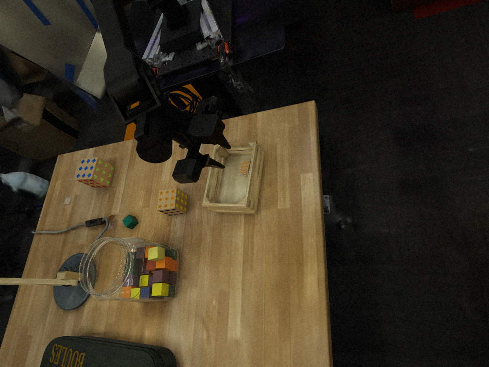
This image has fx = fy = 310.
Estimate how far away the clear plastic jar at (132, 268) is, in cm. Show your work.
Real span ~ 20.6 cm
Opposite edges: (79, 266), (178, 271)
Apparent span = sqrt((178 - 79)**2 + (271 - 266)**2) = 99 px
Depth = focal length * real span / apparent span = 310 * 20.6 / 99 = 64.5 cm
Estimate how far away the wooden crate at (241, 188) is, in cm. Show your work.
Real span ~ 17.0 cm
Opposite edges: (228, 213), (238, 141)
Apparent span = sqrt((238 - 228)**2 + (213 - 141)**2) = 73 px
Depth = focal length * real span / apparent span = 310 * 17.0 / 73 = 72.2 cm
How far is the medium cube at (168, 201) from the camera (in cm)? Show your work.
Real span ~ 7.2 cm
Opposite edges: (158, 200), (187, 203)
Apparent span = sqrt((187 - 158)**2 + (203 - 200)**2) = 29 px
Depth = focal length * real span / apparent span = 310 * 7.2 / 29 = 77.0 cm
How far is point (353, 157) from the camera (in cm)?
141.7
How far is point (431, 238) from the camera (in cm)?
117.8
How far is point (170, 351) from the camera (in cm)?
65.5
